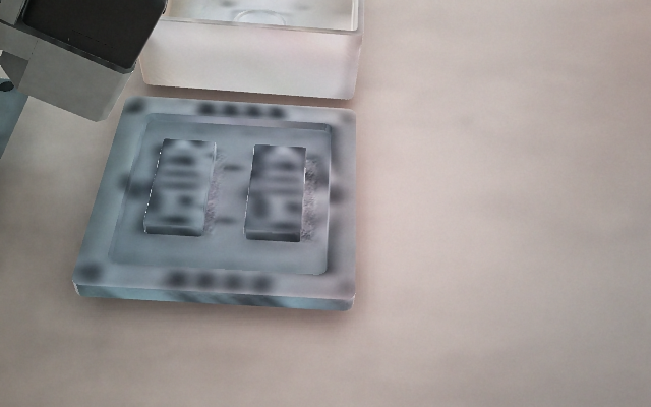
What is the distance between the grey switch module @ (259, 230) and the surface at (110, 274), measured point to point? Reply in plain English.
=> Roughly 0.046 m.
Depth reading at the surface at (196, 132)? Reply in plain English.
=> I'd say 0.269 m.
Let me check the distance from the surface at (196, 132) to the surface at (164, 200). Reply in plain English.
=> Around 0.037 m, point to point.
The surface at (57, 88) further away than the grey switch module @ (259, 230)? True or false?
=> False
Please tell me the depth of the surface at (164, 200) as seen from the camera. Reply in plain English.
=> About 0.241 m from the camera.
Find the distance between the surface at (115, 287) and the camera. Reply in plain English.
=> It's 0.222 m away.
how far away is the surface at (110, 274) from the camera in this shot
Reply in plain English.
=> 0.224 m from the camera.
